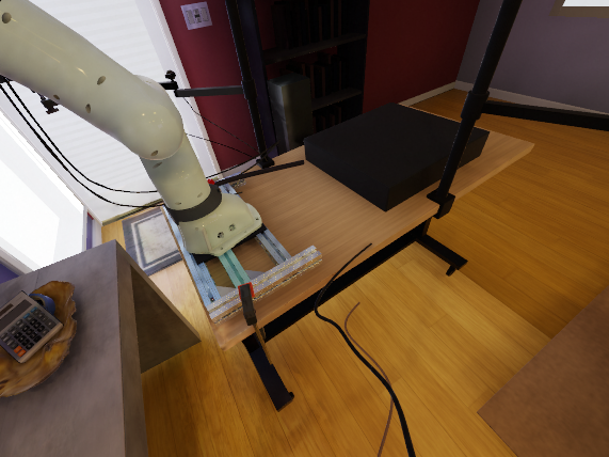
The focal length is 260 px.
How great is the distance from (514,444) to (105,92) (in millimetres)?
1581

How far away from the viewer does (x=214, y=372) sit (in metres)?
1.226

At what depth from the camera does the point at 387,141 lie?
0.895 metres

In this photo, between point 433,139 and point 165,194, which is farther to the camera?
point 433,139

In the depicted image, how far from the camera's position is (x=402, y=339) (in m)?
1.275

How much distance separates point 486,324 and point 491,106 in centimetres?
113.4

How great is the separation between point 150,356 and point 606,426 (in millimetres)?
1876

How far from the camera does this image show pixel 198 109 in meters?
2.020

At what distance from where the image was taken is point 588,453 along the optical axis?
3.084 ft

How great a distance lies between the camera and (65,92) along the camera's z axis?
1.228 feet

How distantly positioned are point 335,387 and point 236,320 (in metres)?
0.816

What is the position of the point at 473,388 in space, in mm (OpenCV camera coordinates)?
(713, 677, 1110)

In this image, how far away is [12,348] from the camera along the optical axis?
55.3 cm

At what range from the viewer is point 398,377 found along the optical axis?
1.157 m

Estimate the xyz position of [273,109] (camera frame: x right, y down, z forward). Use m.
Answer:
(-0.232, -0.877, 1.924)

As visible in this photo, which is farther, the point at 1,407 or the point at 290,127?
the point at 290,127

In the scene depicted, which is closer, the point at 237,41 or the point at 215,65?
the point at 237,41

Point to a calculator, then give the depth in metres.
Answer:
[17,319], 0.584 metres
